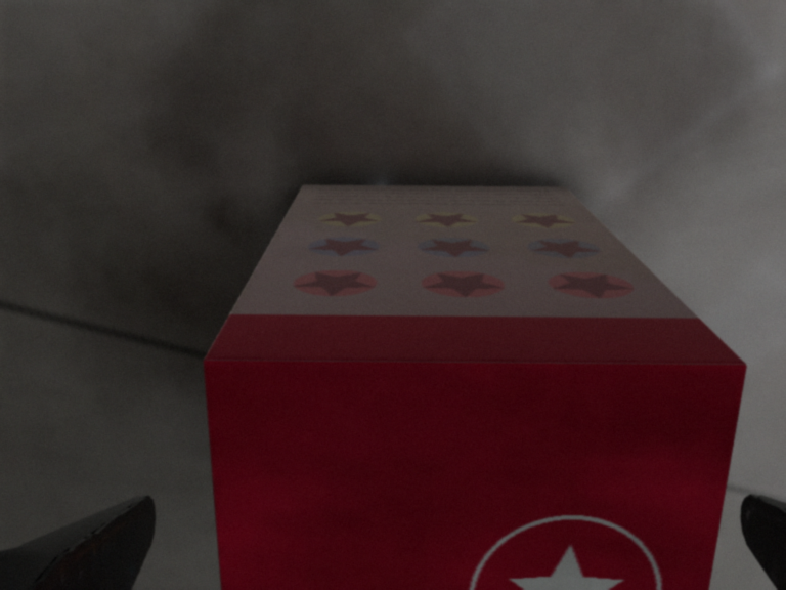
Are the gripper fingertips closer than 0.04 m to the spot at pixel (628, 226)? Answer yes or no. no
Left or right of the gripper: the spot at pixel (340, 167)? Left, that's it.
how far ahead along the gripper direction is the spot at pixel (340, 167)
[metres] Roughly 0.072 m ahead of the tips.
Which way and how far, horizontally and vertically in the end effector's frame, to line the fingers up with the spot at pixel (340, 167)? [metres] To center the spot at pixel (340, 167) on the tool axis, the gripper moves 0.022 m to the left and 0.055 m up.
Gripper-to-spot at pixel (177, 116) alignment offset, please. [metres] Move 0.062 m to the left and 0.068 m up.
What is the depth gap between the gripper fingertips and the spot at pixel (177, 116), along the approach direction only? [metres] It's 0.070 m.
